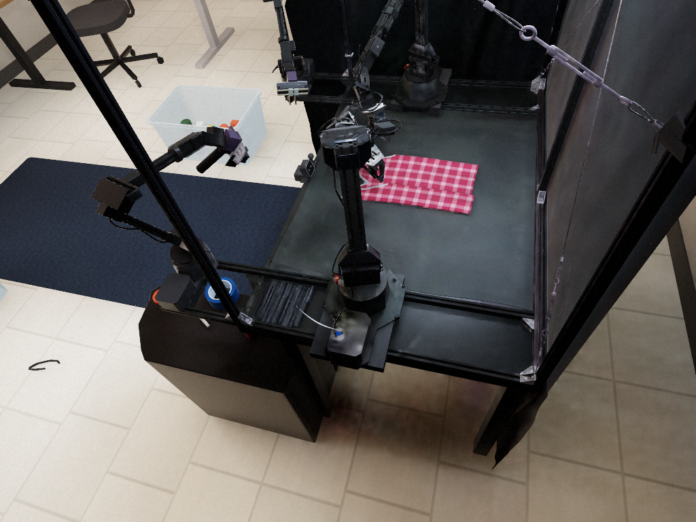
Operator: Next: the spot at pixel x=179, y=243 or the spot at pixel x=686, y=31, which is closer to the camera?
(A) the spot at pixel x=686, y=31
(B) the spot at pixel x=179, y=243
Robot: A
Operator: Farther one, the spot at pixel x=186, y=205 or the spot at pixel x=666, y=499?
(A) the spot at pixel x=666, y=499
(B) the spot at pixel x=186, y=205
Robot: B
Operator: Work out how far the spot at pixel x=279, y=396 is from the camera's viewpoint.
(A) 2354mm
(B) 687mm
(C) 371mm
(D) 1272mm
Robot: D
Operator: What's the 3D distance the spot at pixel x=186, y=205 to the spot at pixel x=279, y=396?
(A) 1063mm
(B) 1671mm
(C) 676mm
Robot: B
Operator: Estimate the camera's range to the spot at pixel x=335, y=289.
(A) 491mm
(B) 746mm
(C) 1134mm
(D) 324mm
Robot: C
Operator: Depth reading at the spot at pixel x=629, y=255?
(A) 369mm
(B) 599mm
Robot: B
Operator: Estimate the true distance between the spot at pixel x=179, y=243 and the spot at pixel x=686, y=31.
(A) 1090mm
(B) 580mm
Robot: A
